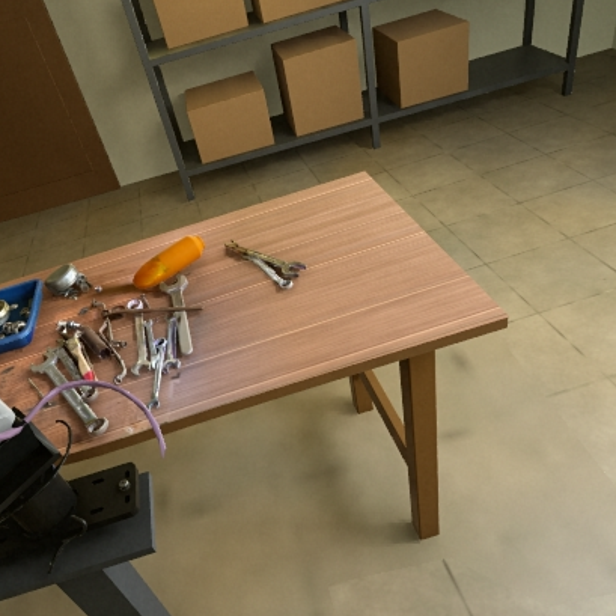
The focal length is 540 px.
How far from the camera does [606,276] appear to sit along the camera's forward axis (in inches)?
70.50

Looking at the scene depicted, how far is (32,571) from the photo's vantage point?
545 millimetres

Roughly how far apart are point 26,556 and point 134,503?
0.142 metres

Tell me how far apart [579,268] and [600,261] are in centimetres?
7.4

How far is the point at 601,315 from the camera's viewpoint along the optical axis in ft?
5.435

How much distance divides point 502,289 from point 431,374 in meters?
1.039

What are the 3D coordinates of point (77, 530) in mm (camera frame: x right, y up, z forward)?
(-247, -239, 546)

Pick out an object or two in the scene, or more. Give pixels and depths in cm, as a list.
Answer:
- orange rounded cylinder (167, 258): 96.4 cm

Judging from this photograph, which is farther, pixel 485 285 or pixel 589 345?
pixel 485 285

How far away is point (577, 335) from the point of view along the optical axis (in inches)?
63.37

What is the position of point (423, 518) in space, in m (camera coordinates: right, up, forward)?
(0.239, -0.442, 1.134)

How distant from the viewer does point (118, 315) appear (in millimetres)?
913

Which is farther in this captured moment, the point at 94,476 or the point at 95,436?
the point at 95,436

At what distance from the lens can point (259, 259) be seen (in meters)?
0.965

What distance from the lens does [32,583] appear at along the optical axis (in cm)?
53.3

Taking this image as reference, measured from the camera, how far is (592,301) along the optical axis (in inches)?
67.26

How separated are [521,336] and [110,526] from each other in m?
1.362

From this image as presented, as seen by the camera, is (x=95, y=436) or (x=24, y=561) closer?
(x=24, y=561)
